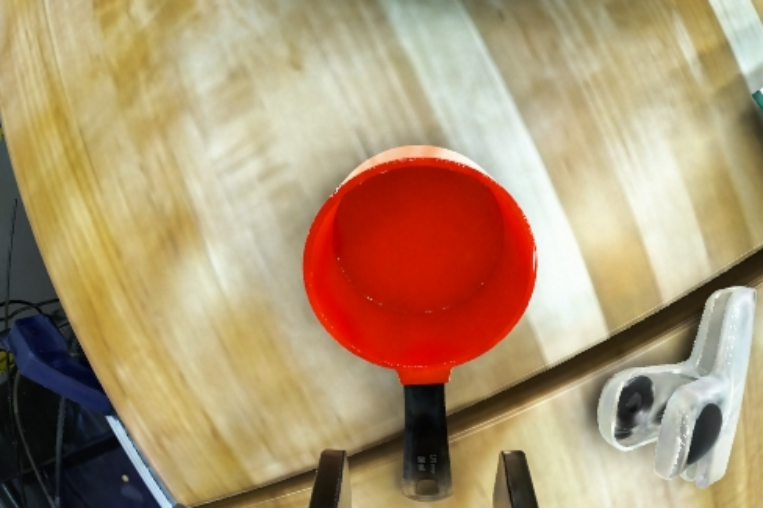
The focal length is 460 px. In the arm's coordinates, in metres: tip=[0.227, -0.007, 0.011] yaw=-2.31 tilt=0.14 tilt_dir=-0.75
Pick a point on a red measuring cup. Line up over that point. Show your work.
Red measuring cup: pixel (408, 244)
Spot straight below the gripper: (421, 435)
Error right in the picture ~ -0.004 m
Error up in the picture ~ 0.062 m
Picture right, in the arm's axes = (cos(yaw), sin(yaw)) = (cos(-2.31), sin(-2.31)) = (-0.674, -0.739)
Picture up, in the arm's axes = (-sin(yaw), cos(yaw)) = (0.739, -0.674)
Move = error right * picture right + error up * picture up = -0.004 * (-0.674, -0.739) + 0.062 * (0.739, -0.674) = (0.049, -0.039) m
Goal = tip + move = (0.227, -0.007) + (0.049, -0.039) = (0.276, -0.046) m
Distance to move = sqrt(0.049**2 + (-0.039)**2) = 0.063 m
Lined up before the move (within 0.02 m)? 0.063 >= 0.02, so no
